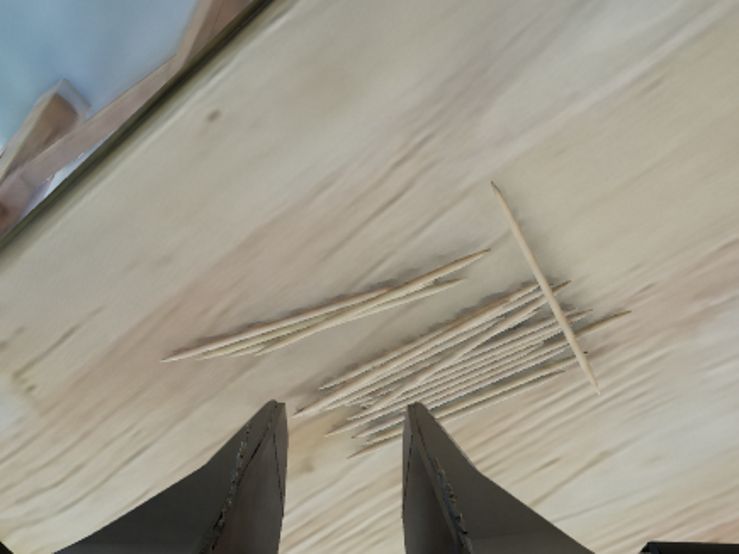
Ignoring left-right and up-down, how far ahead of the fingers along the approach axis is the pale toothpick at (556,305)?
roughly 50 millimeters

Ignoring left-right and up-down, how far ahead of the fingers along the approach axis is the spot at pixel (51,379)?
roughly 52 millimeters

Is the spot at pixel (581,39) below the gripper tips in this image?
no

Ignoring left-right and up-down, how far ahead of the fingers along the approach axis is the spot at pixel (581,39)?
roughly 65 millimeters

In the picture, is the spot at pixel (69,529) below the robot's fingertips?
yes

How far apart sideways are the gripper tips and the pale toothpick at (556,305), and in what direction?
47 millimeters to the right

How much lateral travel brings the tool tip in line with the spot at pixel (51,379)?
80 millimeters to the left

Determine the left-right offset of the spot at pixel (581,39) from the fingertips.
44 millimeters to the right

